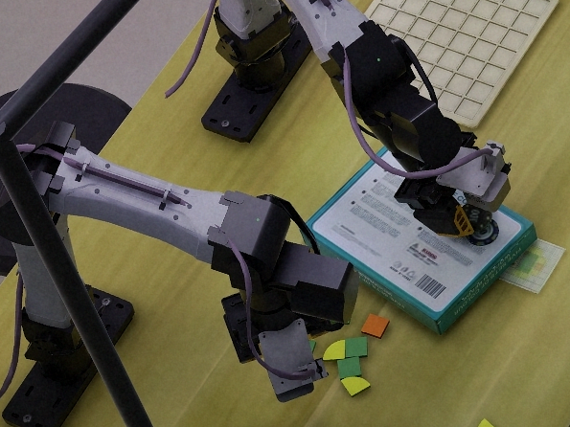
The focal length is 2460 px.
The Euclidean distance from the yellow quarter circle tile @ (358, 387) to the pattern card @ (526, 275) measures twenty-four centimetres.
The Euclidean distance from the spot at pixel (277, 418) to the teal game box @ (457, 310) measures twenty-four centimetres.
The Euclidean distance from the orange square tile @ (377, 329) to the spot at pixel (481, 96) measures thirty-five centimetres.
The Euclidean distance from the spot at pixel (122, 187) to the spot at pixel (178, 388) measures forty-four centimetres.
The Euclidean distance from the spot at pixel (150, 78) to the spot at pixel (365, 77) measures one hundred forty-five centimetres.
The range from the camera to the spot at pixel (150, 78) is four hundred thirteen centimetres.
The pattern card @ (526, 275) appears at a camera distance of two hundred eighty-eight centimetres.
